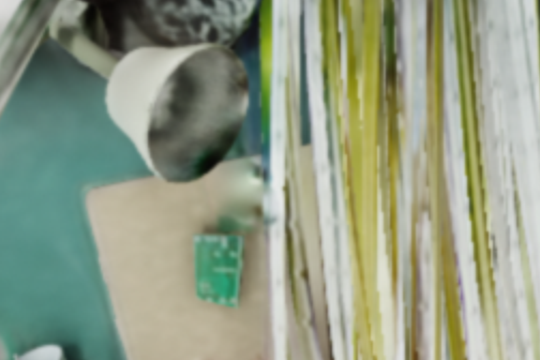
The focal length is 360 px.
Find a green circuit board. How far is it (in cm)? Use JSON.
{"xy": [228, 279], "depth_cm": 17.2}
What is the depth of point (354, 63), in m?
0.17
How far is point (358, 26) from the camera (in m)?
0.17
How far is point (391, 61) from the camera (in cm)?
15.8
